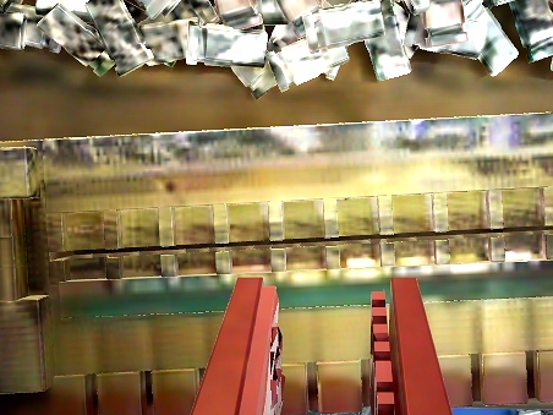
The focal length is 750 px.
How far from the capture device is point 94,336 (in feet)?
0.54

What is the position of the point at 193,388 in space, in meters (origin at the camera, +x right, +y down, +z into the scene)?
(-0.017, 0.039, 0.162)

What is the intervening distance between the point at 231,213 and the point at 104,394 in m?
0.05

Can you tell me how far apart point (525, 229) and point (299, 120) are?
0.193 ft

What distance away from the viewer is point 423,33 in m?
0.16

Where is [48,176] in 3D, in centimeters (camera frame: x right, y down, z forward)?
(-4.9, -0.7, 16.5)

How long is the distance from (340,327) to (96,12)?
3.35 inches

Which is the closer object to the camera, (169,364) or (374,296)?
(374,296)

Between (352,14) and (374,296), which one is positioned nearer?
(374,296)

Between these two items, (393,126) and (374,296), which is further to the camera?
(393,126)

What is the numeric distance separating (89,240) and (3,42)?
4.8 cm

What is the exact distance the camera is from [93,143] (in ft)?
0.54

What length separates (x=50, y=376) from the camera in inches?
6.43

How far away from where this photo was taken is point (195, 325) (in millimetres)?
162

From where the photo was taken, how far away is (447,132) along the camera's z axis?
6.16 inches

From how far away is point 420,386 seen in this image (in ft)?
0.29

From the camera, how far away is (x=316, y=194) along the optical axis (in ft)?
0.52

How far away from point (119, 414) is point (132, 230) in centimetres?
3.9

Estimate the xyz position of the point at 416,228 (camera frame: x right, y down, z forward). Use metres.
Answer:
(0.030, 0.005, 0.160)

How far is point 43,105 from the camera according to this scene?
7.10 inches

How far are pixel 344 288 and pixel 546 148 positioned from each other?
0.05 m
